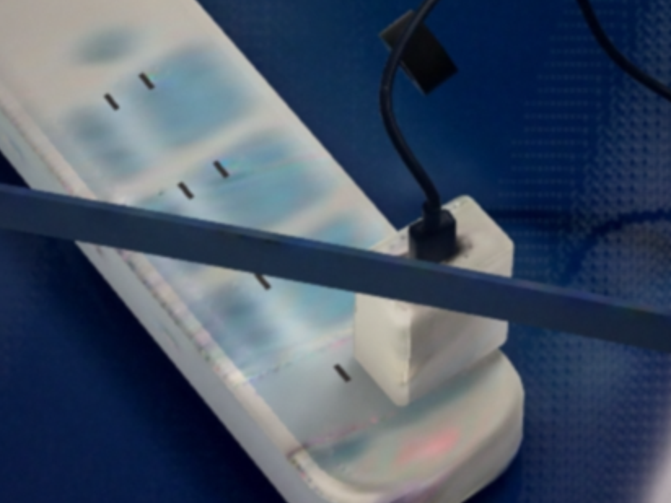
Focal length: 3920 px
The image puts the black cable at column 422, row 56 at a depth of 1.1 meters.
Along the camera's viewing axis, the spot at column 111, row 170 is 1.2 meters out.
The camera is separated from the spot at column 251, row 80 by 1.3 meters.
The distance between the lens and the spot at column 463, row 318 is 1.2 meters.
